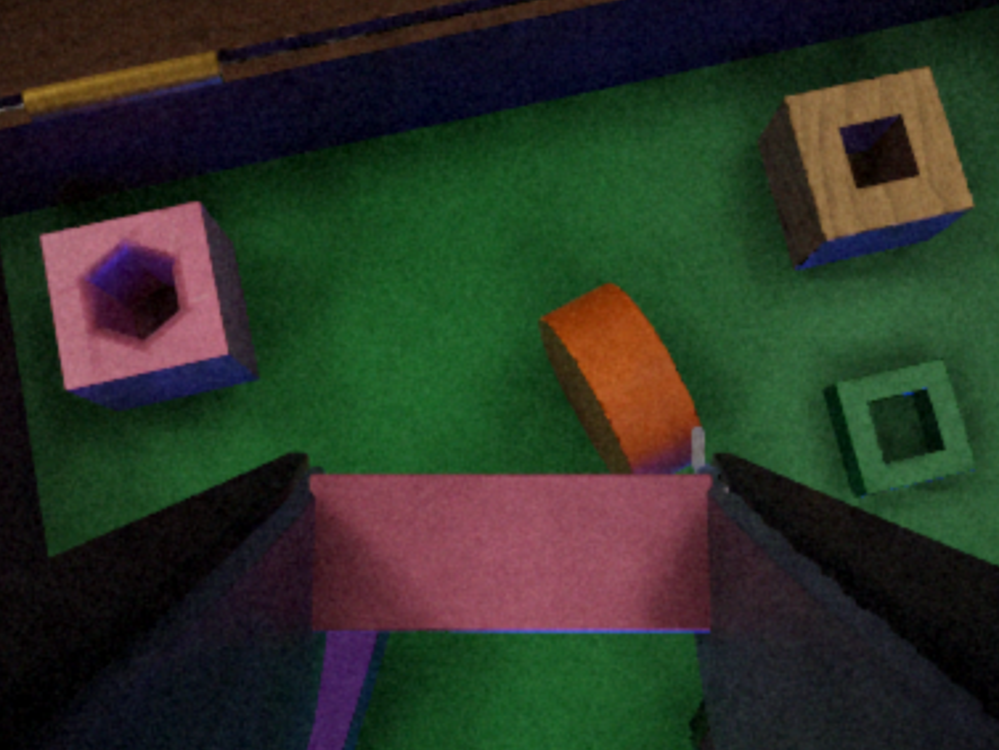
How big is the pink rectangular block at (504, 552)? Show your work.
True size ≈ 2.9 cm
Opposite edges: (315, 552), (706, 552)
Size in pixels = 706 − 315 = 391 px
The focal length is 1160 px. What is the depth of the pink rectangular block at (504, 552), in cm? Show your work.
Distance = focal length × true size ÷ size in pixels = 1160 × 2.9 ÷ 391 = 8.6 cm
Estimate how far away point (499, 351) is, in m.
0.209
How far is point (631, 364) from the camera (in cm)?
17.6
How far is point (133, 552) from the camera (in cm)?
6.8
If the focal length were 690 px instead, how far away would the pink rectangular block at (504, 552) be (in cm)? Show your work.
Distance = focal length × true size ÷ size in pixels = 690 × 2.9 ÷ 391 = 5.1 cm
